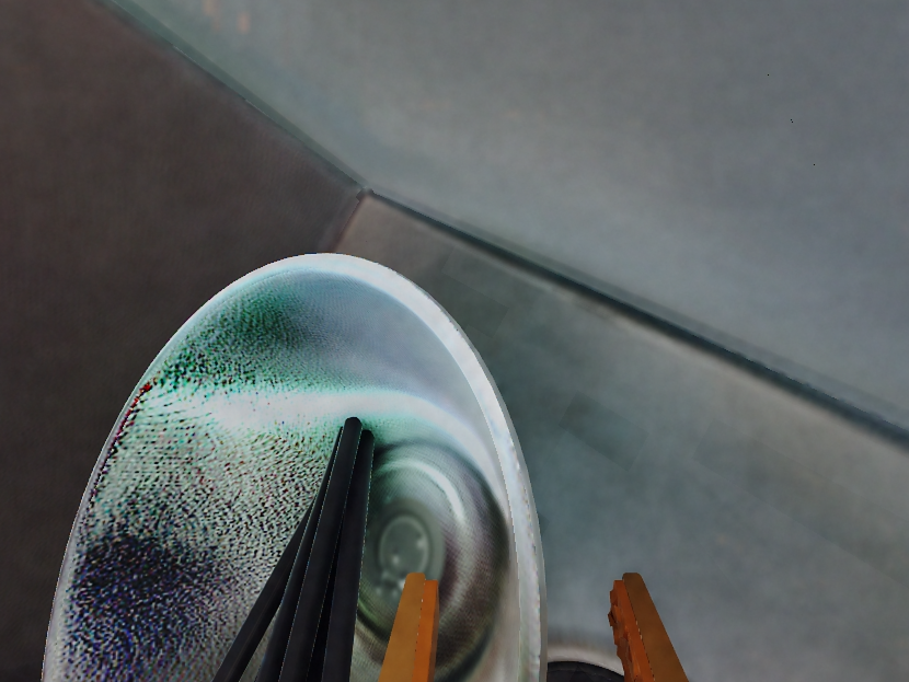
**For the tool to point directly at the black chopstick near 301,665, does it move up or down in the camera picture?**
Down

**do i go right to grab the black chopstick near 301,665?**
No

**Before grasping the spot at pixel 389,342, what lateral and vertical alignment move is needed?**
1.8 inches left and 1.1 inches up

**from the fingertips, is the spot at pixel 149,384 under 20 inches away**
Yes

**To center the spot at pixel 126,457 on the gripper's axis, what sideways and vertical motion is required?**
6.3 inches left and 1.0 inches down

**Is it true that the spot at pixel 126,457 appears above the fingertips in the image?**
Yes

